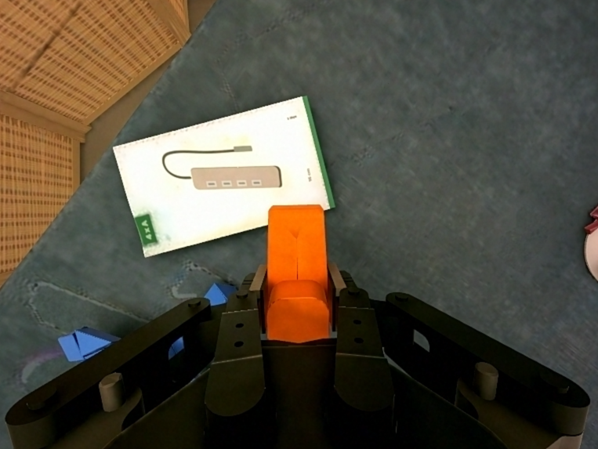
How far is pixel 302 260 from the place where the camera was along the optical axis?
0.441 feet

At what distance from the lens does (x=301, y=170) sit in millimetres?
254

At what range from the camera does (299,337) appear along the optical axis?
116mm

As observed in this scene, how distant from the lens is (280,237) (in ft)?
0.454

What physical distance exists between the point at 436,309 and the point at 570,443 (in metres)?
0.043

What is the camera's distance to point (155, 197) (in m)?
0.254

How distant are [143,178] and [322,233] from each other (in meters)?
0.207

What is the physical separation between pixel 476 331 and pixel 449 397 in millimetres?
22

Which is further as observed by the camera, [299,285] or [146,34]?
[146,34]

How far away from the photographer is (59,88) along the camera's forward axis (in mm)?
792

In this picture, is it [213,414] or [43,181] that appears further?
[43,181]

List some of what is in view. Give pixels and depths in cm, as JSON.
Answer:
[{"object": "orange block", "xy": [303, 226], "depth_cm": 14.0}]

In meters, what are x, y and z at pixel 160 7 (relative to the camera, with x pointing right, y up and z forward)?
(-0.420, 0.658, 0.782)

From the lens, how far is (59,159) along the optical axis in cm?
89.8

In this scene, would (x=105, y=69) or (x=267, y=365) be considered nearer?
(x=267, y=365)

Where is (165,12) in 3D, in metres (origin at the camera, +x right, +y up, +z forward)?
(-0.416, 0.663, 0.805)

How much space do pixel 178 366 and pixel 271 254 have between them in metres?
0.062

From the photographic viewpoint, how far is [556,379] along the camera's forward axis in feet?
0.200
